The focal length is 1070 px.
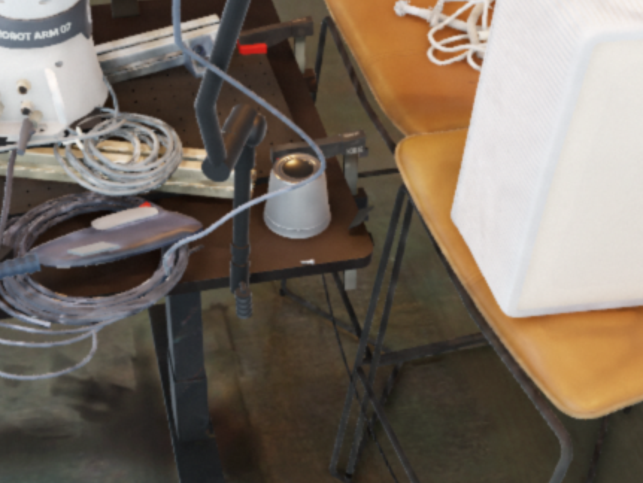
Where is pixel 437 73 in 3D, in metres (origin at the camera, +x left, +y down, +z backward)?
(-0.160, -0.233, -1.515)

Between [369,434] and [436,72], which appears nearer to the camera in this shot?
[436,72]

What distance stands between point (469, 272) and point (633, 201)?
0.228 m

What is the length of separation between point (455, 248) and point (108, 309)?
0.413 metres

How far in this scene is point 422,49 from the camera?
1.569 metres

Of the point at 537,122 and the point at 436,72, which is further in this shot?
the point at 436,72

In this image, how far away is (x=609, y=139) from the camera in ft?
3.300

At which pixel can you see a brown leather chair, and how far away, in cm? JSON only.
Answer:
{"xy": [613, 354], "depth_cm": 112.3}

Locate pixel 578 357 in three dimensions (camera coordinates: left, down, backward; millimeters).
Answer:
(-260, 118, -1119)

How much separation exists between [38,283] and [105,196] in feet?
0.516

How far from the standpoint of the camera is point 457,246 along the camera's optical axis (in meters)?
1.264

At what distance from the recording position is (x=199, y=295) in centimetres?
155.7

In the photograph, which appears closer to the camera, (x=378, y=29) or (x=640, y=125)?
(x=640, y=125)

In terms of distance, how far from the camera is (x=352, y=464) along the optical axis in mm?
1817

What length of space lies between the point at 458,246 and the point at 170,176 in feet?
1.124

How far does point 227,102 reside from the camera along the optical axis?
139.1 centimetres

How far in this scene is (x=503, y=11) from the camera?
105.6cm

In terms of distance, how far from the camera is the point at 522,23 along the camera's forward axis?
1020 millimetres
